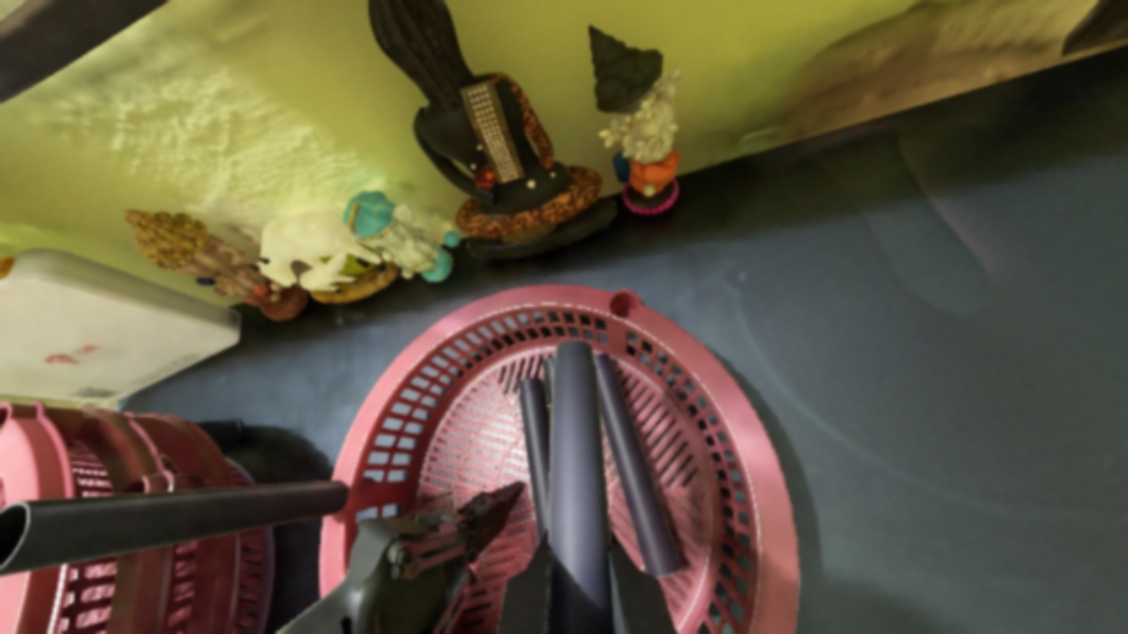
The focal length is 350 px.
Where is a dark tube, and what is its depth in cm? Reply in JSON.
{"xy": [586, 515], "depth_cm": 12.3}
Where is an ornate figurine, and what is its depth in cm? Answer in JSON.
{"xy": [171, 243], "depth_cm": 30.5}
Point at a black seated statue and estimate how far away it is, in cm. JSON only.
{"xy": [543, 191], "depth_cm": 31.5}
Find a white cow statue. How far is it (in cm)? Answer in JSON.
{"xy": [355, 270], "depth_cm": 38.4}
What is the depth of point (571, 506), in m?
0.12
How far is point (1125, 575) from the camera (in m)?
0.20
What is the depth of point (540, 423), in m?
0.28
